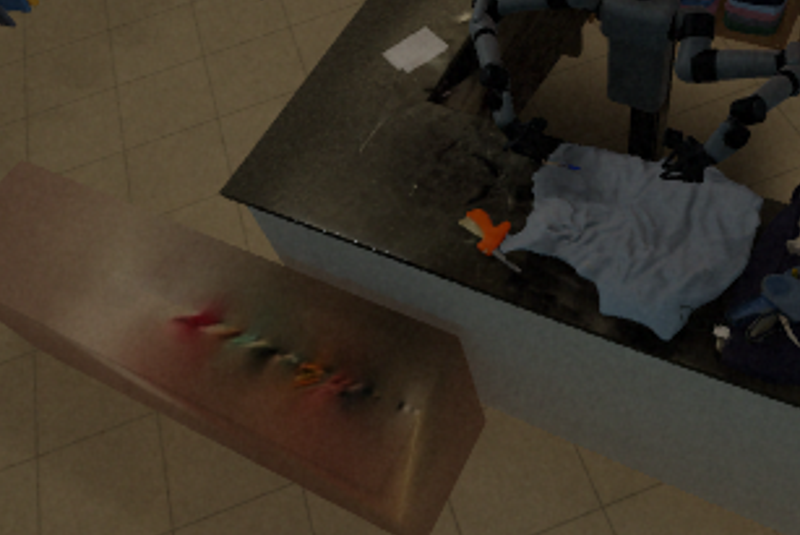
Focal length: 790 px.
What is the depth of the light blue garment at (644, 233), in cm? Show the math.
Actual span ≈ 59.1 cm
Edge pixels: (534, 181), (737, 278)
Span in the image = √((737 − 534)² + (278 − 181)²) = 225 px
Depth = focal length × actual span ÷ span in the image = 790 × 59.1 ÷ 225 = 207.5 cm
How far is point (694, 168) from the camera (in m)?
1.822
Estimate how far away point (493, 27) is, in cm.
217.8
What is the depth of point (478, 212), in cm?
212.3
